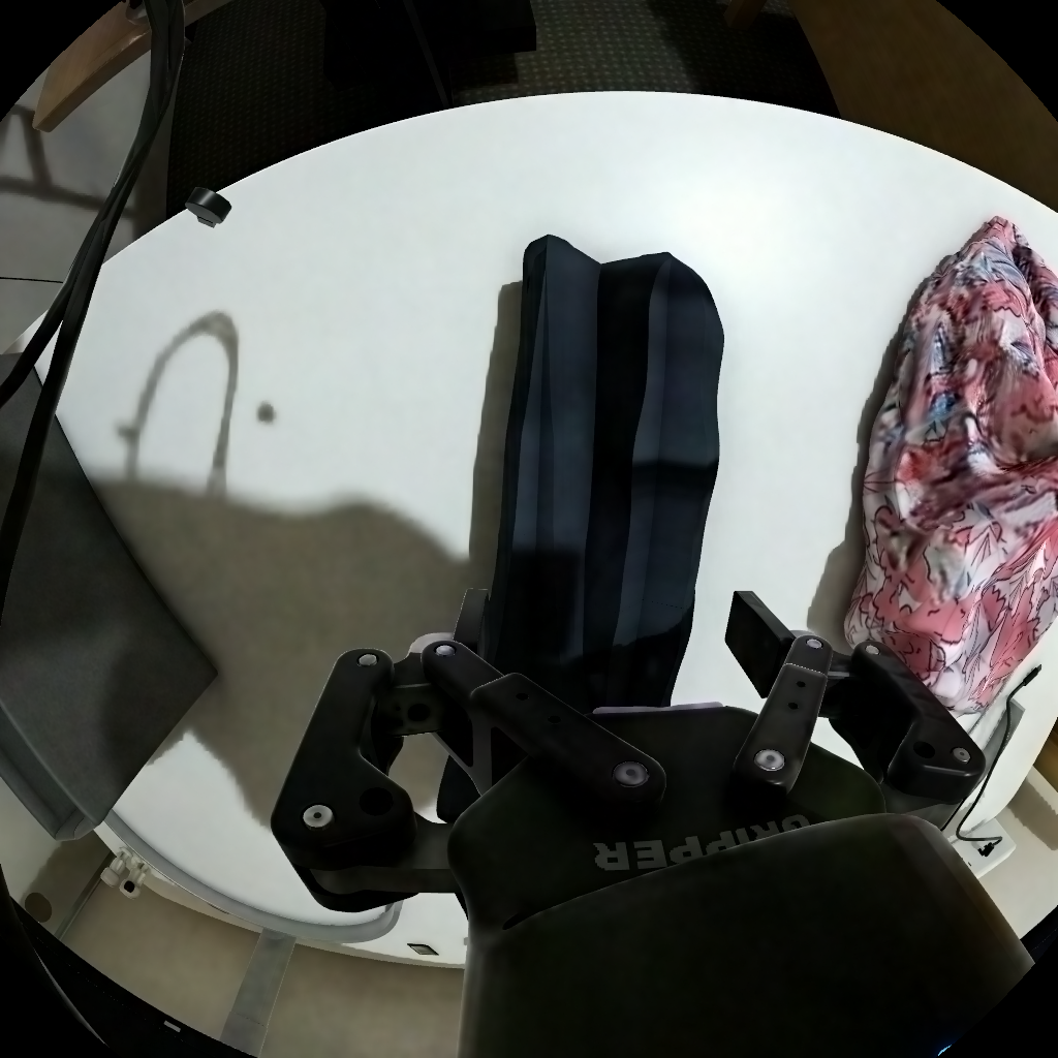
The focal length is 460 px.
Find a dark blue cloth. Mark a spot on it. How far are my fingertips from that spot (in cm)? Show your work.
Where the fingertips would meet: pixel (609, 600), depth ≈ 16.7 cm
Dark blue cloth: pixel (649, 355), depth ≈ 13.7 cm
Ahead = object depth - fingertip depth = 13.7 - 16.7 = -3.0 cm
Right of the fingertips ≈ 0.9 cm
Down from the fingertips ≈ -8.2 cm
Distance = √(ahead² + right² + down²) = √((-3.0)² + 0.9² + (-8.2)²) = 8.8 cm
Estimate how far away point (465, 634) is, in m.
0.121
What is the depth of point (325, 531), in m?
0.203
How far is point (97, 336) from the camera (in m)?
0.170
